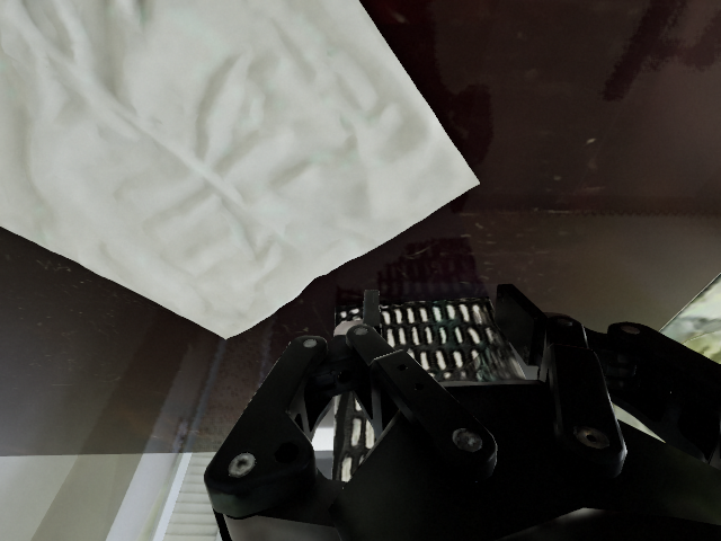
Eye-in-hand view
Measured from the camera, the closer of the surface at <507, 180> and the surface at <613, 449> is the surface at <613, 449>.
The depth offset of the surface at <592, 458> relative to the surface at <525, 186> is -10.5 cm.
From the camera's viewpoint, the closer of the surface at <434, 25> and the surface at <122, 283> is the surface at <434, 25>.
